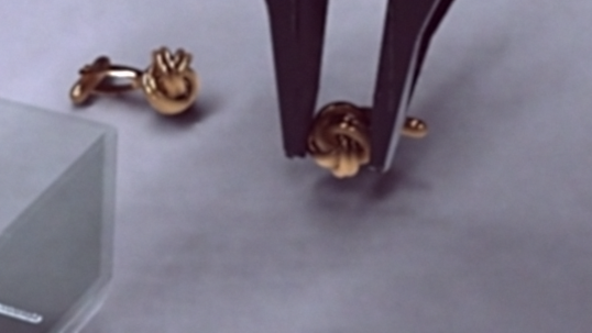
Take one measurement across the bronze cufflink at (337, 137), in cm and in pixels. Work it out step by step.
Real size ≈ 1.5 cm
Edge pixels: (335, 175), (340, 101)
Size in the image = √((340 - 335)² + (175 - 101)²) = 74 px
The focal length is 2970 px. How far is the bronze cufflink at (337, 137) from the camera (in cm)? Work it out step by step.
Distance = focal length × real size / size in the image = 2970 × 1.5 / 74 = 60.2 cm
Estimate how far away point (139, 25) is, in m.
0.67
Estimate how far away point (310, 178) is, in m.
0.61
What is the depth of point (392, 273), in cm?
57.4
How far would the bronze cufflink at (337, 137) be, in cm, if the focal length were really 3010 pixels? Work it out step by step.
Distance = focal length × real size / size in the image = 3010 × 1.5 / 74 = 61.0 cm
